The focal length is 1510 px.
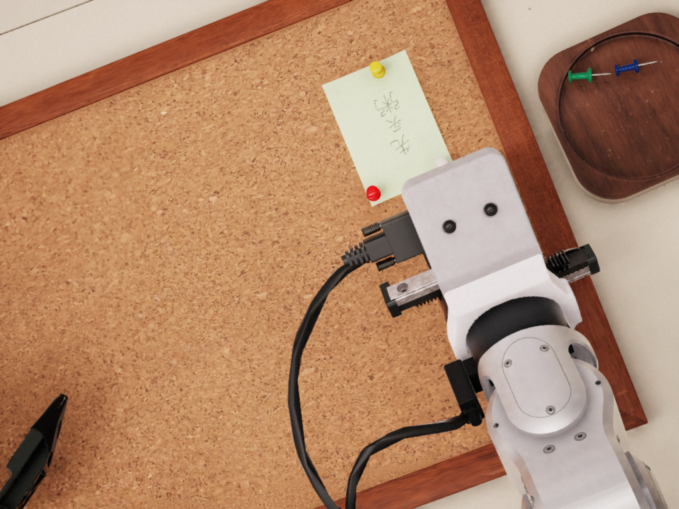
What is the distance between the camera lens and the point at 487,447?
2.660ft

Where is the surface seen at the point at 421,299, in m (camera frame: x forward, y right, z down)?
(0.742, 0.040, 0.022)

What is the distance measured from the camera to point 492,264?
689 mm

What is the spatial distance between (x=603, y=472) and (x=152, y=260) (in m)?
0.33

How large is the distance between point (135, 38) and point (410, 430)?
330mm

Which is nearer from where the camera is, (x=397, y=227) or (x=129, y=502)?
(x=397, y=227)

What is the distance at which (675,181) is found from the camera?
835 millimetres

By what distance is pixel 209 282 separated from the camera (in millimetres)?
849

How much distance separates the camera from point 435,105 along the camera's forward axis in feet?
2.78

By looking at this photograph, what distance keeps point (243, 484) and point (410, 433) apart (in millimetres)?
170

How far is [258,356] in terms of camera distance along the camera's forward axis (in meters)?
0.84

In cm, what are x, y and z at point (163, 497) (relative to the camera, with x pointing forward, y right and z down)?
(83.4, -9.7, 13.4)

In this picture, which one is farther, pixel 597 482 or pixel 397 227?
pixel 397 227

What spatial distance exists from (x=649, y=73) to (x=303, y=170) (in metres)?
0.20

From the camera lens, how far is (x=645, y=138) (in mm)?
830

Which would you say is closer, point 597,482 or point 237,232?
point 597,482

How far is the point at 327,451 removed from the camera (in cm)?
82.5

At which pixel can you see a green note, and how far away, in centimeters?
[409, 134], 84.4 centimeters
